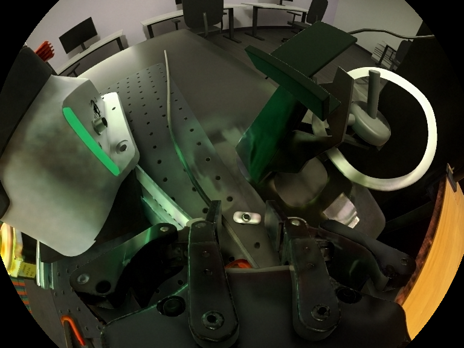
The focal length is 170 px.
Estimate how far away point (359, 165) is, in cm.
57.6
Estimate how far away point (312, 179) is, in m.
0.180
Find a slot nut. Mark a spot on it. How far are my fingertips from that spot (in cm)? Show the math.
Where the fingertips would meet: pixel (243, 211), depth ~ 13.0 cm
Slot nut: pixel (237, 217), depth ~ 14.7 cm
Forward = object depth - fingertip depth = 14.7 - 13.0 = 1.7 cm
Right of the fingertips ~ -0.4 cm
Down from the fingertips ~ 1.0 cm
Total distance = sqrt(forward**2 + right**2 + down**2) = sqrt(1.7**2 + (-0.4)**2 + 1.0**2) = 2.0 cm
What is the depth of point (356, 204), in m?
0.162
